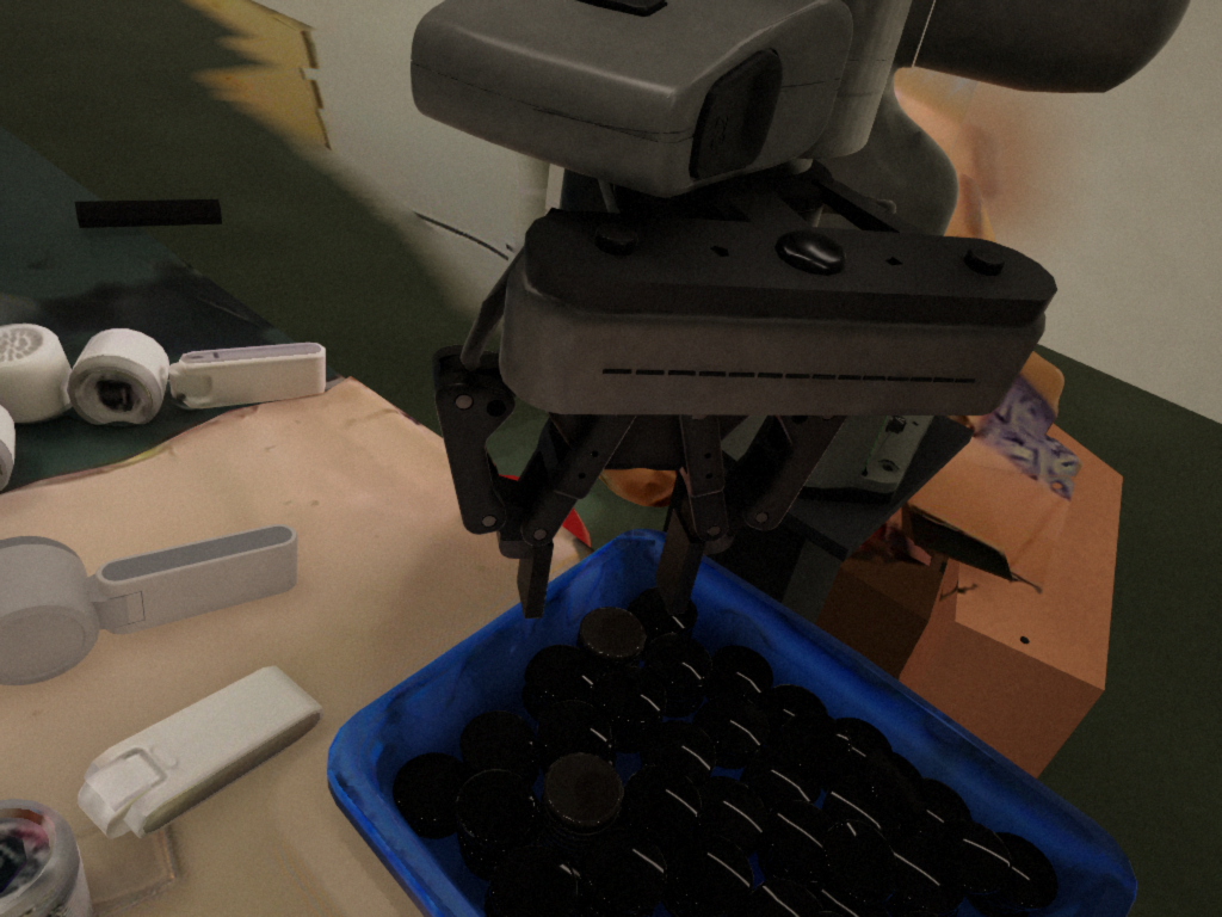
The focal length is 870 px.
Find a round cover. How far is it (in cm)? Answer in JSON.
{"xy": [569, 798], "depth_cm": 39.1}
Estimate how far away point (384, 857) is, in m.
0.362
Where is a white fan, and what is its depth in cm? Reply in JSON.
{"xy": [168, 789], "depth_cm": 36.7}
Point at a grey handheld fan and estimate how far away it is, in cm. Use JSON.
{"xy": [135, 591], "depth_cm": 44.7}
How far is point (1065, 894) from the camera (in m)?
0.403
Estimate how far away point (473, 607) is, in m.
0.522
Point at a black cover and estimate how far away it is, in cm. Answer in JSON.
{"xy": [708, 890], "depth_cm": 37.6}
